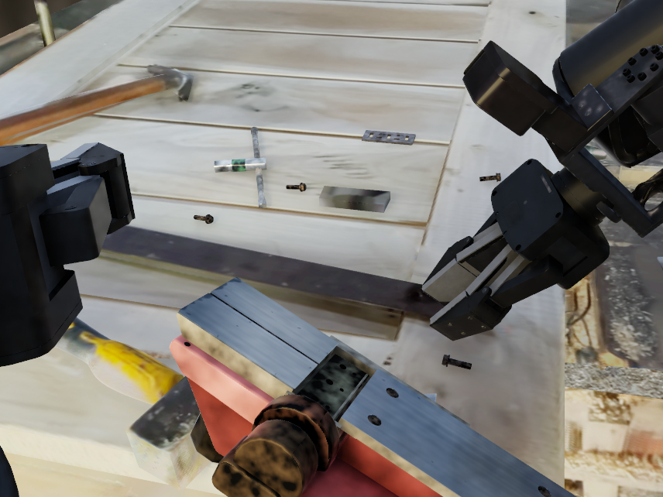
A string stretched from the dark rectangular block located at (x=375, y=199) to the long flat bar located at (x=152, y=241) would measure 24.8 centimetres.
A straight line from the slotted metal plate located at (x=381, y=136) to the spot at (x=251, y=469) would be 63.3 centimetres long.
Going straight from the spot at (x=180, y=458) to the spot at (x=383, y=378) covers 15.4 centimetres.
